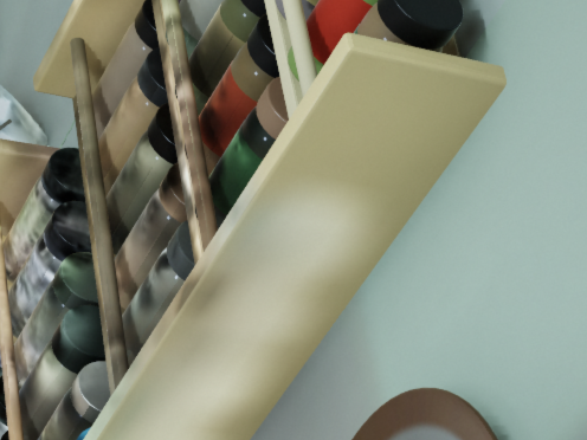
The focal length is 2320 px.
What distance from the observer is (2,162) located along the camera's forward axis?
1621mm

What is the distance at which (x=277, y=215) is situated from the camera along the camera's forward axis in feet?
4.028

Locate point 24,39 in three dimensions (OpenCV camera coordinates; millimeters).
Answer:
(-222, -149, 1919)

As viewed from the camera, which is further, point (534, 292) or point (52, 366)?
point (52, 366)

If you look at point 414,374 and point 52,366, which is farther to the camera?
point 52,366

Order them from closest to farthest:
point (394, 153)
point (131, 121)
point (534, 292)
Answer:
point (534, 292)
point (394, 153)
point (131, 121)

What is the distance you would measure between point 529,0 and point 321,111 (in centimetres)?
12.0

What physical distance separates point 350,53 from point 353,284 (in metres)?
0.187

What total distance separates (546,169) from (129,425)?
1.147 ft

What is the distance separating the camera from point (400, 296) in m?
1.241

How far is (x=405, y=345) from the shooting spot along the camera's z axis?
48.25 inches

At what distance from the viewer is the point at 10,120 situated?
191.8 cm

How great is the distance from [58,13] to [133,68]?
35.4cm

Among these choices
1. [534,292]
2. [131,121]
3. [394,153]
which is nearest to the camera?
[534,292]

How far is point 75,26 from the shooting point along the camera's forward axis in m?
1.534

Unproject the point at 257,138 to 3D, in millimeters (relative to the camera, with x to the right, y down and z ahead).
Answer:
(-20, -45, 1299)

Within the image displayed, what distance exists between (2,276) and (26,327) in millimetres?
46

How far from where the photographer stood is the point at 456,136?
120.1 centimetres

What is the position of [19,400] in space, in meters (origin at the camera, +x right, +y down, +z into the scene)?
(-0.180, 0.119, 1.535)

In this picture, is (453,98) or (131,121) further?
(131,121)

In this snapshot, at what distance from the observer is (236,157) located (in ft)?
4.316

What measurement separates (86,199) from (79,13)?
0.122 metres

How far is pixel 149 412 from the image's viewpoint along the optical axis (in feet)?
4.425
